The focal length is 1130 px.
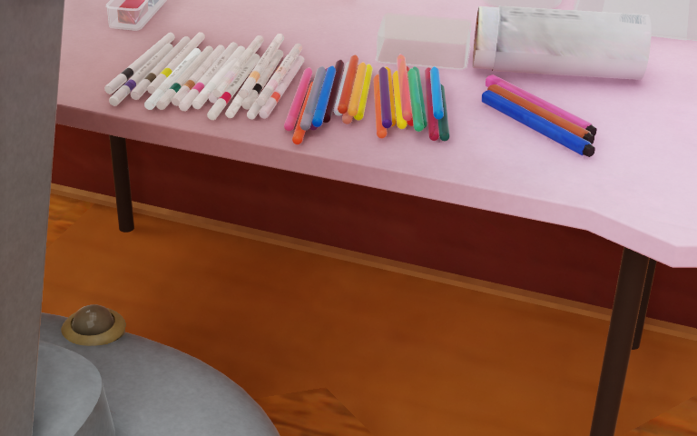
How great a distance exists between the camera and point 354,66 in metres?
1.075

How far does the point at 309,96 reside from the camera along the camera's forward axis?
1.022 metres

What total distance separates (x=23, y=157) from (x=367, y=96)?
1.204 ft

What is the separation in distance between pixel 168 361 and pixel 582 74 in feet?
1.596

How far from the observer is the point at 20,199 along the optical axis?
786 mm

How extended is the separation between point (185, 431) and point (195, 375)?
3.22 inches

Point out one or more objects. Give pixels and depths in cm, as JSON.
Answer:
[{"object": "white tube", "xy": [591, 46], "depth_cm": 106.5}, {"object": "clear tray", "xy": [407, 37], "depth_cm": 110.5}]

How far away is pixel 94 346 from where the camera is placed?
1.104 metres

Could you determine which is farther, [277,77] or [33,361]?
[277,77]

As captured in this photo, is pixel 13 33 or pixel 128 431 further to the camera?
pixel 128 431

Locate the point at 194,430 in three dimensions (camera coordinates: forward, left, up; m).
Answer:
(1.008, 0.137, -0.189)

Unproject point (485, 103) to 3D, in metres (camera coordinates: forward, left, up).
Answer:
(1.045, -0.127, 0.106)

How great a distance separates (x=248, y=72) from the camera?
1.082 meters

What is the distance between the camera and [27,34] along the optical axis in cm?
75.5

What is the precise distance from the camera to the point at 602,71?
1.079 metres

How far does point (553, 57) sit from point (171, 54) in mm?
370

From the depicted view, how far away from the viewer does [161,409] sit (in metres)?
1.029

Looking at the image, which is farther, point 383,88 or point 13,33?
point 383,88
